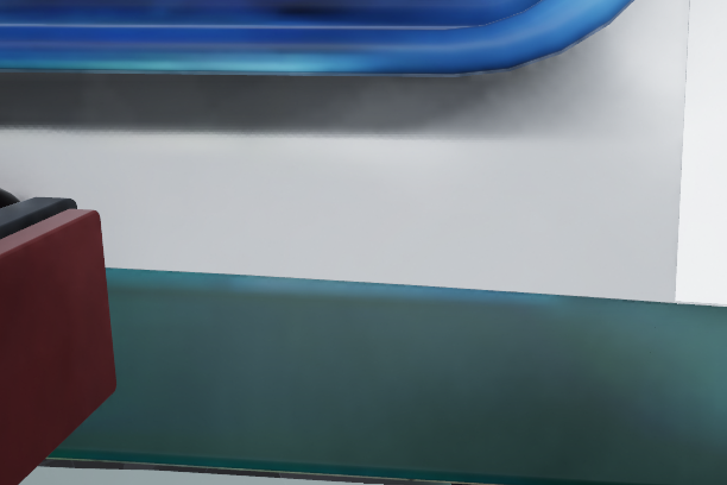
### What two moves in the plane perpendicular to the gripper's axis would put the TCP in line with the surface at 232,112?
left: 49 mm and up: 15 mm

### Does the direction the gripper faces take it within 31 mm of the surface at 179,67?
no

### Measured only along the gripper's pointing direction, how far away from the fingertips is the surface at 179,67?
28 mm

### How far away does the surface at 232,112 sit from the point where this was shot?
179 mm

